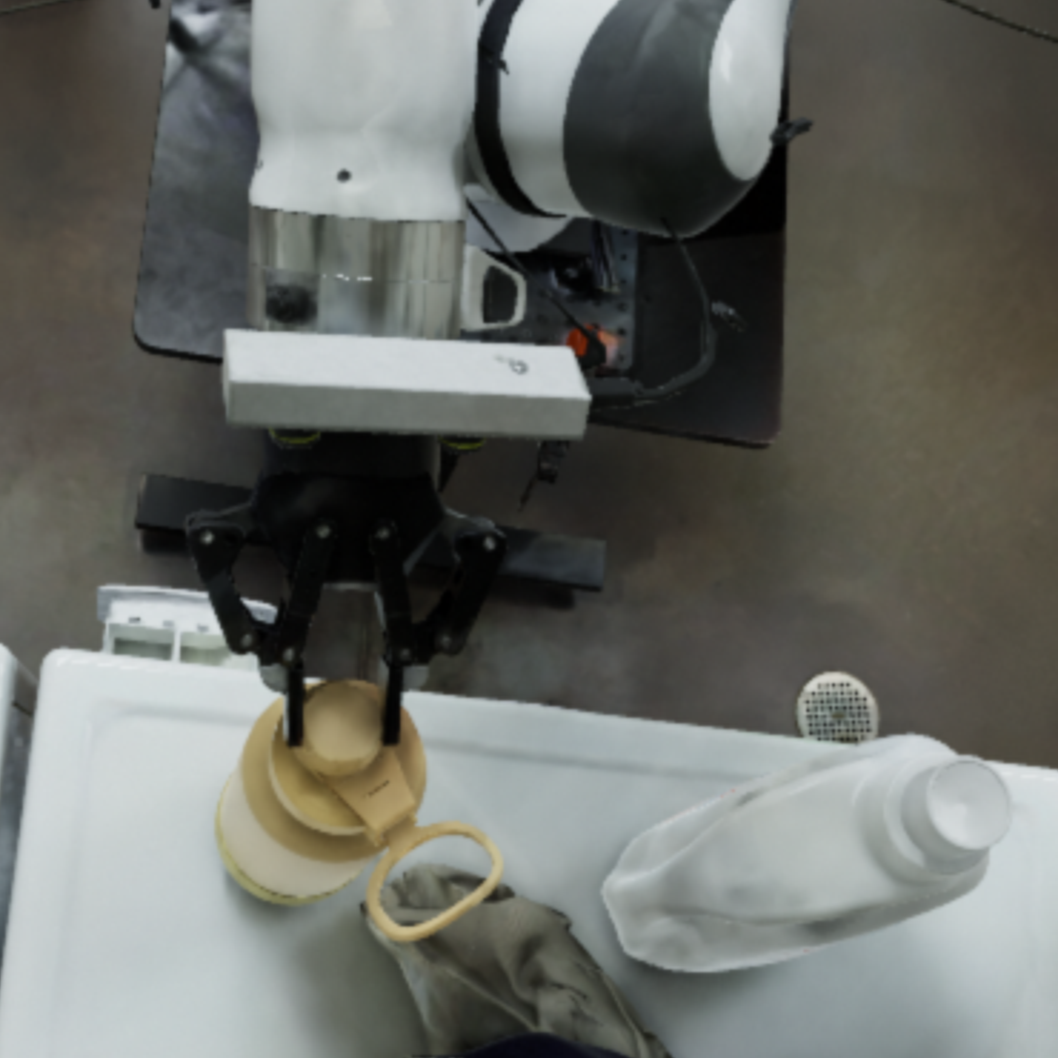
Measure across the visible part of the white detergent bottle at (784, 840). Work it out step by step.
Actual size ≈ 9.7 cm
Endpoints: (763, 775), (820, 948)
Size in the image = sqrt((820 - 763)^2 + (948 - 775)^2) = 182 px
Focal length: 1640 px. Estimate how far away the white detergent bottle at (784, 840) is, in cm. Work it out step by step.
Depth = focal length * actual size / size in the image = 1640 * 9.7 / 182 = 87.4 cm
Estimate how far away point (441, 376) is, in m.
0.600
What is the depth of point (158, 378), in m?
2.197
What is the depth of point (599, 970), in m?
1.001
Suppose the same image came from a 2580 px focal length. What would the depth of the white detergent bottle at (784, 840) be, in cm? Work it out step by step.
Depth = focal length * actual size / size in the image = 2580 * 9.7 / 182 = 137.5 cm
